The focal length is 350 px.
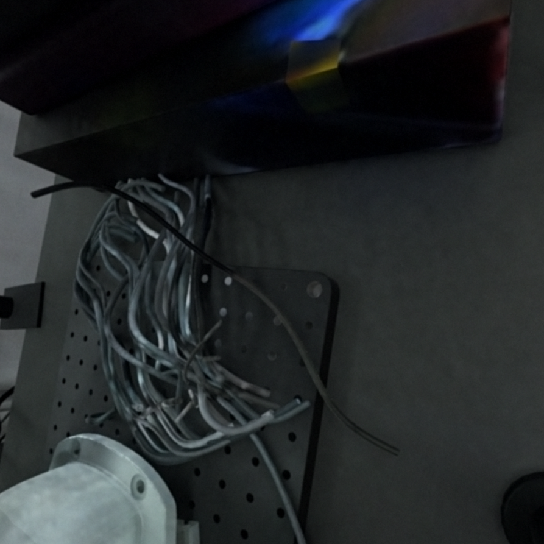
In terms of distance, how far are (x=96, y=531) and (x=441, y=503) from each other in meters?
0.205

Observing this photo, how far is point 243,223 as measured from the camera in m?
0.308

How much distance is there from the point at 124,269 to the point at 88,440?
0.527ft

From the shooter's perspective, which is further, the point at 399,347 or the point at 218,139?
the point at 218,139

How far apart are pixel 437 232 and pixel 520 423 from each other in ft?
0.385

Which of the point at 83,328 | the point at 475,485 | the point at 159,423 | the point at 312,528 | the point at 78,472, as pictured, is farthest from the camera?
the point at 83,328

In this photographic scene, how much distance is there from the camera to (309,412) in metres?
0.227

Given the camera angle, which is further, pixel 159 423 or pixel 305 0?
pixel 159 423

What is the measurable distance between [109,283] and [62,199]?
0.615 feet

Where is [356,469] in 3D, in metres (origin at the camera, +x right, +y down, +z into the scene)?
(0.055, 0.130, 0.219)

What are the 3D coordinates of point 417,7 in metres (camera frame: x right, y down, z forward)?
(0.062, -0.111, 0.160)

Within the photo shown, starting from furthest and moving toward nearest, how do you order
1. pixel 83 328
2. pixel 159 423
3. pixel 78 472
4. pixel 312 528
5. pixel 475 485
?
pixel 83 328
pixel 159 423
pixel 78 472
pixel 312 528
pixel 475 485

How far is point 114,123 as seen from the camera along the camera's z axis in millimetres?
268

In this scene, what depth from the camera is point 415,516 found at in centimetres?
19.7

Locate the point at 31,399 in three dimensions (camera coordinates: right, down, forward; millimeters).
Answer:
(-302, 163, 433)

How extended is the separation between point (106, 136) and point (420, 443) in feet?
1.015

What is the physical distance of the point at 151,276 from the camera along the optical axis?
33.3 centimetres

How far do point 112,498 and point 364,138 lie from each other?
28.9 cm

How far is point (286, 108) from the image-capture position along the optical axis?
0.215 m

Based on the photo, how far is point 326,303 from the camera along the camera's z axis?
236 millimetres

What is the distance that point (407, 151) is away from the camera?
0.243 m

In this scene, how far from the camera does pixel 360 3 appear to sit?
0.176 meters
